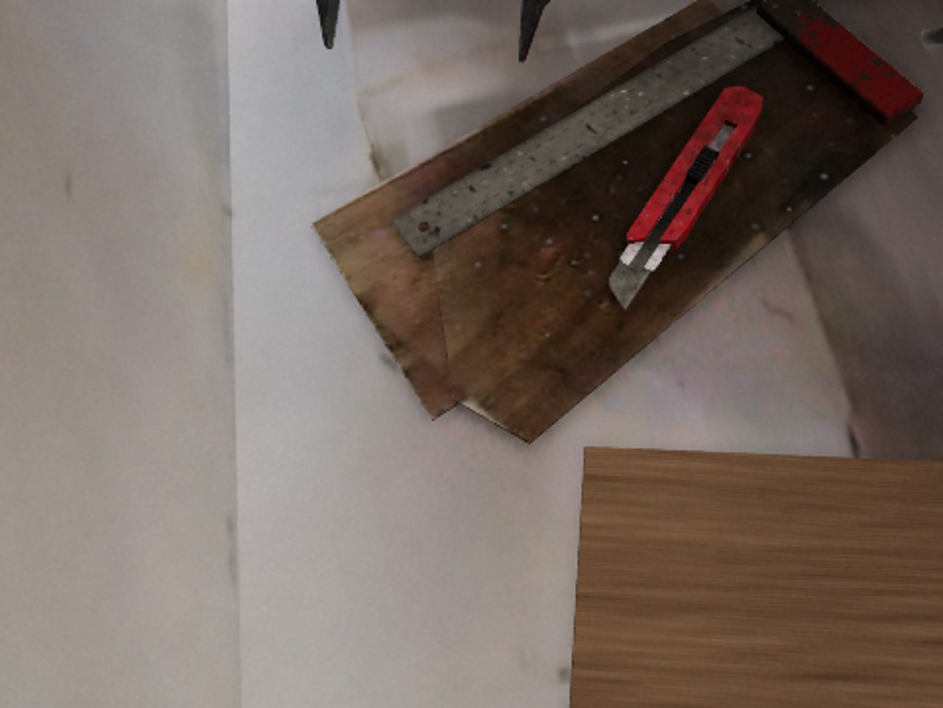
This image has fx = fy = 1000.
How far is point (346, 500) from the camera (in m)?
0.52
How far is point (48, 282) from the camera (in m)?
0.36
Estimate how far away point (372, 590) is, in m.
0.49
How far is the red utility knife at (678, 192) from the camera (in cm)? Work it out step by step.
True size ≈ 2.9 cm
Edges: (662, 182), (703, 209)
Size in the image = √((703 - 662)² + (209 - 182)²) = 49 px
Distance = focal length × true size / size in the image = 1000 × 2.9 / 49 = 59.2 cm
